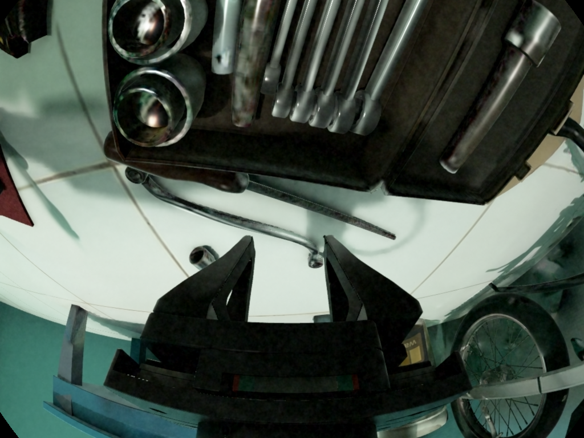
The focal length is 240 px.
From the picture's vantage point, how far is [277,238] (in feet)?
0.900

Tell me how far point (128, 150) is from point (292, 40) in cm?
12.0

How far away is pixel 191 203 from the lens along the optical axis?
216 millimetres

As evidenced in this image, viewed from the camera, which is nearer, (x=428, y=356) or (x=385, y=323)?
(x=385, y=323)

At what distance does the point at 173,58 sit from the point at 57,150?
0.170 meters

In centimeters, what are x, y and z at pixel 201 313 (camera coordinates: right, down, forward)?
(-2.6, 2.7, 6.3)

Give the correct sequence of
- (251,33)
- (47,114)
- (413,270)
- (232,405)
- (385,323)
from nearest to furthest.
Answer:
(232,405)
(385,323)
(251,33)
(47,114)
(413,270)

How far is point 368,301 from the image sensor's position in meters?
0.068

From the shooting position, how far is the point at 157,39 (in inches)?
2.96

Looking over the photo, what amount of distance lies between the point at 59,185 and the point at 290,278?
0.338 metres

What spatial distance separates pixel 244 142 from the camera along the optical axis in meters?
0.156

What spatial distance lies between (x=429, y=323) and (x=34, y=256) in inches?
52.71

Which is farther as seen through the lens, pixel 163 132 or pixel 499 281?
pixel 499 281

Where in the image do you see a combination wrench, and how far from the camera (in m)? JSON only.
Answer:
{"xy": [321, 116], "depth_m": 0.130}

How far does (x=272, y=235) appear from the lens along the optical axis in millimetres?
256

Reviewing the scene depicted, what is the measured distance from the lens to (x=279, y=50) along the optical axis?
106 millimetres

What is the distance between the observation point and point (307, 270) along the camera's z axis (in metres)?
0.343

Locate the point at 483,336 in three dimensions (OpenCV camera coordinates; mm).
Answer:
(893, 547, 782)

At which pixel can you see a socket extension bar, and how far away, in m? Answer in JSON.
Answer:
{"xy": [499, 93], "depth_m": 0.095}

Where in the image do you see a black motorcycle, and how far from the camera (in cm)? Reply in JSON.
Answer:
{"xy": [522, 307], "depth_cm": 39.4}
